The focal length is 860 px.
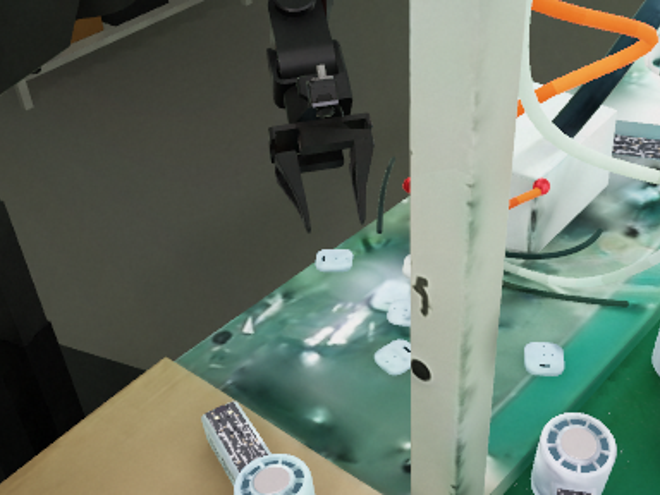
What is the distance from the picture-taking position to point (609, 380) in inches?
29.03

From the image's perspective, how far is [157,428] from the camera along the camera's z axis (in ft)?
2.283

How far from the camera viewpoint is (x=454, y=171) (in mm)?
421

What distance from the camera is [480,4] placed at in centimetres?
36.1

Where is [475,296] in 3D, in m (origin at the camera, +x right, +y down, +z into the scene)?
(0.080, 0.027, 0.472)

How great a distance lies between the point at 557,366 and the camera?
2.364 feet

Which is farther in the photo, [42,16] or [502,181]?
[42,16]

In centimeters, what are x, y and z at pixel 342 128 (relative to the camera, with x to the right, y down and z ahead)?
(1.3, -11.7, 84.0)

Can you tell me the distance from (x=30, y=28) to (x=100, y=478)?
15.59 inches

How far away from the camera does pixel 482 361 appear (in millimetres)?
518

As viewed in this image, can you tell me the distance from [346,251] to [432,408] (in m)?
0.335

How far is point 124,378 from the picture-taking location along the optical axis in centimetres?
146.3

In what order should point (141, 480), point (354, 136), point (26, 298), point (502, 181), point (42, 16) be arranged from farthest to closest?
point (26, 298), point (354, 136), point (42, 16), point (141, 480), point (502, 181)

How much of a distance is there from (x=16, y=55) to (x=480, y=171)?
499mm

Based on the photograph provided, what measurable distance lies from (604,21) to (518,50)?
63mm

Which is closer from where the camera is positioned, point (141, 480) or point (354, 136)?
point (141, 480)

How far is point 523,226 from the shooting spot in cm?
82.2
